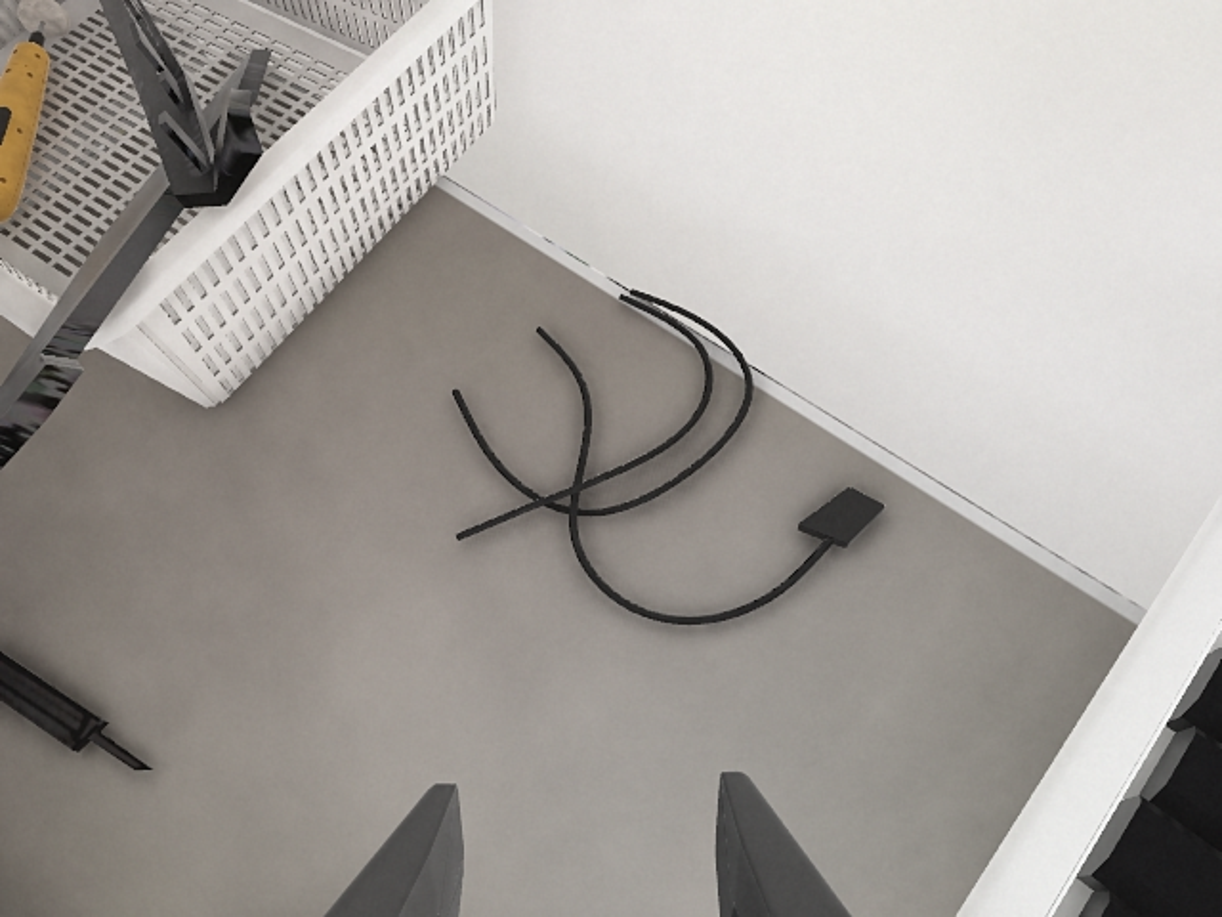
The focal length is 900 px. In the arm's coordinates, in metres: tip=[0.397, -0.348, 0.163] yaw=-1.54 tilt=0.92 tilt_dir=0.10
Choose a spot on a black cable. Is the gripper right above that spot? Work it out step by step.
Black cable: pixel (629, 467)
Spot straight below the gripper: (660, 879)
Gap right in the picture ≈ -0.010 m
Gap up in the picture ≈ 0.169 m
Picture right, in the arm's axes = (cos(yaw), sin(yaw)) = (cos(-1.54), sin(-1.54)) = (0.031, -1.000)
Picture up, in the arm's axes = (-sin(yaw), cos(yaw)) = (1.000, 0.031)
Move = gap right × picture right + gap up × picture up = -0.010 × (0.031, -1.000) + 0.169 × (1.000, 0.031) = (0.169, 0.015) m
Goal = tip + move = (0.397, -0.348) + (0.169, 0.015) = (0.566, -0.333) m
Length of the move = √(0.169² + 0.015²) = 0.170 m
Lined up (within 0.02 m)? 0.170 ≥ 0.02, so no
